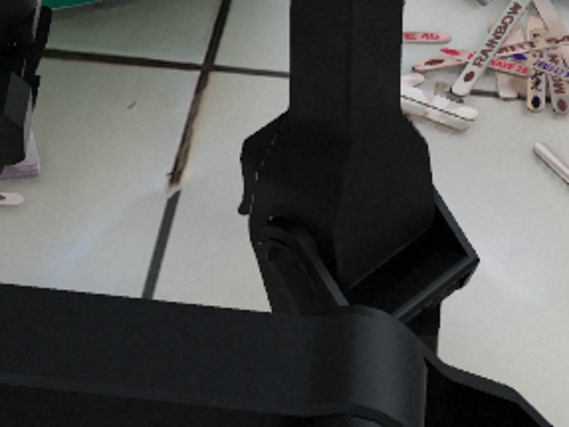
The camera sees the point at column 296, row 201 at a depth of 1.29 m.
The point at column 322, row 32 sits 1.25 m from the camera.
From where the picture was taken, the point at column 389, row 32 is about 1.26 m away.
